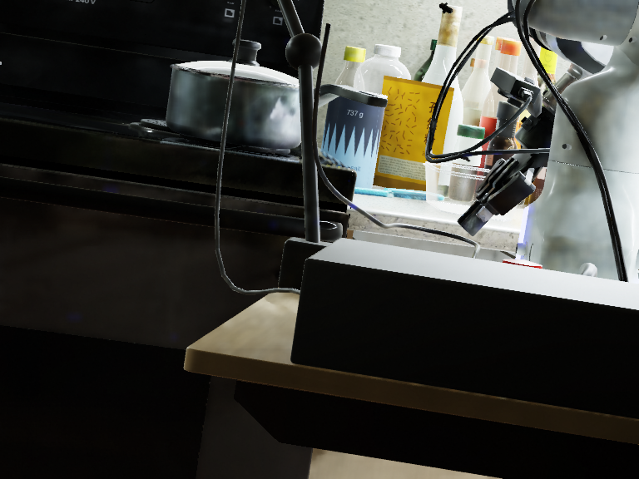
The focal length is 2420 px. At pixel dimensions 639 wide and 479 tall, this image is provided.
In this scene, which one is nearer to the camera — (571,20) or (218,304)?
(571,20)

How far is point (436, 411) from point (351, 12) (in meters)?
1.861

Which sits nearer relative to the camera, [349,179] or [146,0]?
[349,179]

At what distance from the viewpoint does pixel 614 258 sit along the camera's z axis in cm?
261.9

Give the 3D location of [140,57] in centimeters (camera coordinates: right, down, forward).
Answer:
(-27.0, -27.4, 364.7)

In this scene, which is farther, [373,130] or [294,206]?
[373,130]

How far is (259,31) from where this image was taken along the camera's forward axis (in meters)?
3.652

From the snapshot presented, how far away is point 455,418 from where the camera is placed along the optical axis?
2085mm

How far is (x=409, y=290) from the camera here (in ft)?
6.604

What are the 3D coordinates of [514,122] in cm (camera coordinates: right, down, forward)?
(28.8, -17.3, 357.0)

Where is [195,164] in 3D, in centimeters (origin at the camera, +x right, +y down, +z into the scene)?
(-15.8, -9.6, 309.2)

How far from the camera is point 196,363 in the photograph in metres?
2.031

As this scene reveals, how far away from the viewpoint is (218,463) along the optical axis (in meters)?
3.134

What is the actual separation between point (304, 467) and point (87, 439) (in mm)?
285

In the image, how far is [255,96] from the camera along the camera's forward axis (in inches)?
124.83

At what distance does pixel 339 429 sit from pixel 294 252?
1.737 feet

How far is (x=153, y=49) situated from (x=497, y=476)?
1.704 meters

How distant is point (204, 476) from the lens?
10.280ft

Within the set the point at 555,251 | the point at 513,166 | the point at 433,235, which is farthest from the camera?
the point at 433,235

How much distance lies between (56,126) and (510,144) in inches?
30.95

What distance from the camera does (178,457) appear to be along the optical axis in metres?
3.124

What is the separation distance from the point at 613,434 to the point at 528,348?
0.100 m

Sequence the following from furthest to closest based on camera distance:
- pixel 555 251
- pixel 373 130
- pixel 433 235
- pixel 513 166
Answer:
pixel 373 130 > pixel 433 235 > pixel 513 166 > pixel 555 251
